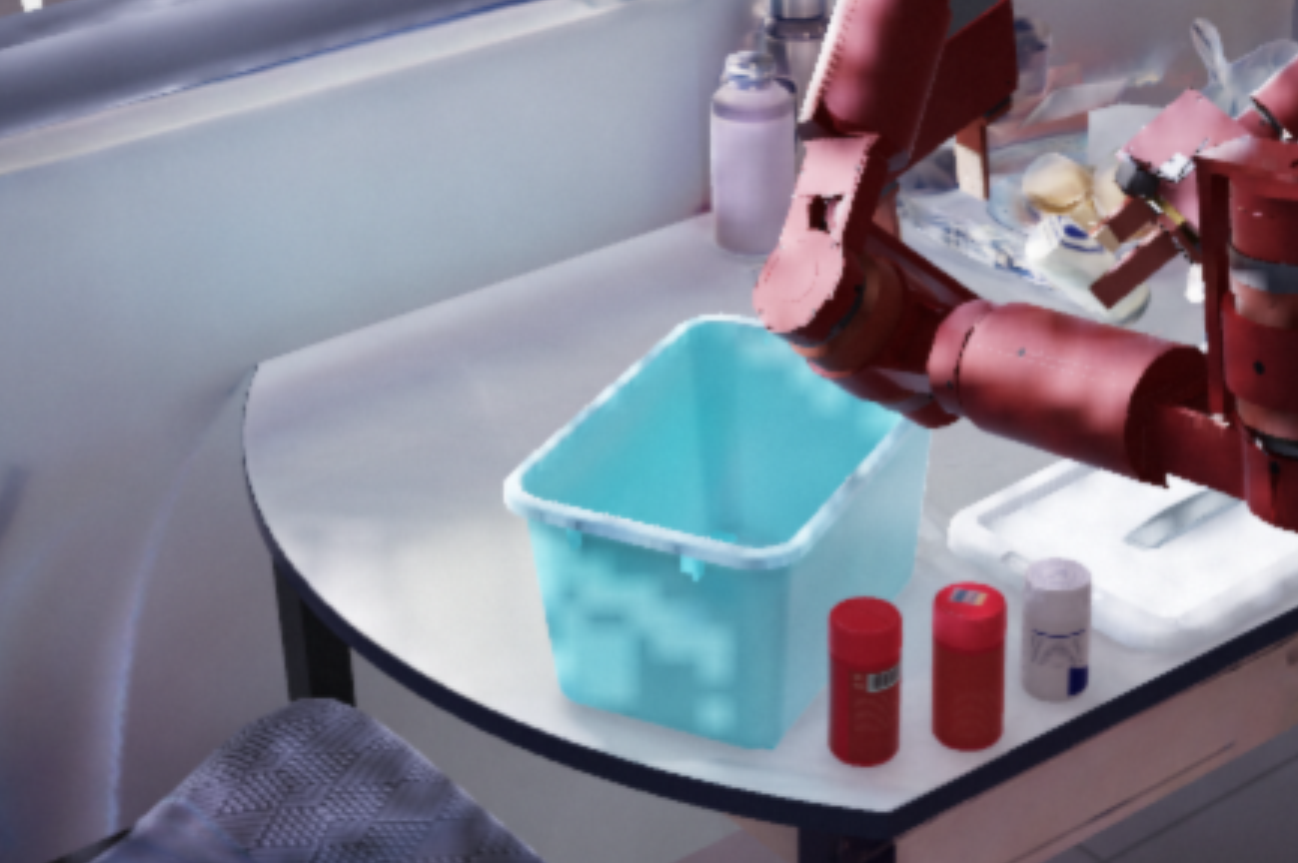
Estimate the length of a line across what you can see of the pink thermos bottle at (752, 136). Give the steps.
Physical size: about 19.3 cm
Endpoints: (752, 50), (752, 257)
Apparent size = 257 - 50 = 207 px
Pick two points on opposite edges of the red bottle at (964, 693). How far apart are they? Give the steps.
Physical size: about 4.6 cm
Endpoints: (932, 693), (1003, 693)
Apparent size = 1003 - 932 = 71 px
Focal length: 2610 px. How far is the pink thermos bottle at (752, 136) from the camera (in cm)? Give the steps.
Distance from the camera = focal length * physical size / apparent size = 2610 * 19.3 / 207 = 243.3 cm
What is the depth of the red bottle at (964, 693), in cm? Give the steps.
Distance from the camera = focal length * physical size / apparent size = 2610 * 4.6 / 71 = 169.1 cm
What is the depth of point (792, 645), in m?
1.697
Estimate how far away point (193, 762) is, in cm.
238.7
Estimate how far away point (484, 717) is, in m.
1.793
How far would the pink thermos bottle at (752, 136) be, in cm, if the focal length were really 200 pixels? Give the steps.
Distance from the camera = focal length * physical size / apparent size = 200 * 19.3 / 207 = 18.6 cm
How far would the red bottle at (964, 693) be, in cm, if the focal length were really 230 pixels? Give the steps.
Distance from the camera = focal length * physical size / apparent size = 230 * 4.6 / 71 = 14.9 cm
